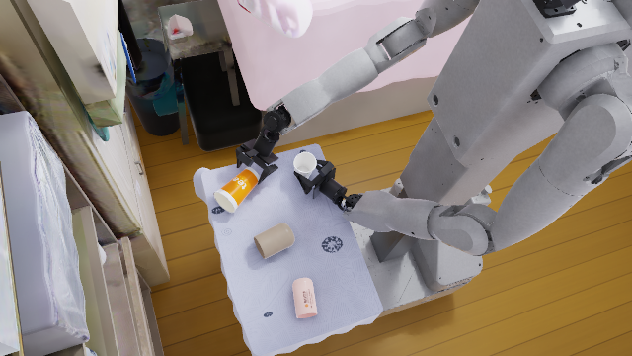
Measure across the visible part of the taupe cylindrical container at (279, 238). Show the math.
Physical size ≈ 7.5 cm
Opposite edges: (269, 228), (280, 251)
Size in pixels = √((280 − 269)² + (251 − 228)²) = 25 px
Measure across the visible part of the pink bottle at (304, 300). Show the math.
Physical size ≈ 11.9 cm
Opposite edges: (301, 278), (307, 317)
Size in pixels = √((307 − 301)² + (317 − 278)²) = 39 px
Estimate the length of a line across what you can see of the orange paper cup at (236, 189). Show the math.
Physical size ≈ 15.2 cm
Opposite edges: (221, 205), (255, 171)
Size in pixels = √((255 − 221)² + (205 − 171)²) = 48 px
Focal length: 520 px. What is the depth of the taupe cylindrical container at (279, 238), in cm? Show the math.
Distance from the camera = focal length × physical size ÷ size in pixels = 520 × 7.5 ÷ 25 = 156.0 cm
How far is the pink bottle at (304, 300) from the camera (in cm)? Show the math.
Distance from the camera = focal length × physical size ÷ size in pixels = 520 × 11.9 ÷ 39 = 158.7 cm
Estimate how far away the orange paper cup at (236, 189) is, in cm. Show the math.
Distance from the camera = focal length × physical size ÷ size in pixels = 520 × 15.2 ÷ 48 = 164.7 cm
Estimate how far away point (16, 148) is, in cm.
84.0
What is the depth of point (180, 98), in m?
2.21
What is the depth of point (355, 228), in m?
2.20
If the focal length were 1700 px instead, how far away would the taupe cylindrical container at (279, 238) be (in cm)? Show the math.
Distance from the camera = focal length × physical size ÷ size in pixels = 1700 × 7.5 ÷ 25 = 510.0 cm
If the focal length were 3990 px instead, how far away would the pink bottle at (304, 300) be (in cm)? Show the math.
Distance from the camera = focal length × physical size ÷ size in pixels = 3990 × 11.9 ÷ 39 = 1217.5 cm
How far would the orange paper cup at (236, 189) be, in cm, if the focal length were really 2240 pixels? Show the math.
Distance from the camera = focal length × physical size ÷ size in pixels = 2240 × 15.2 ÷ 48 = 709.3 cm
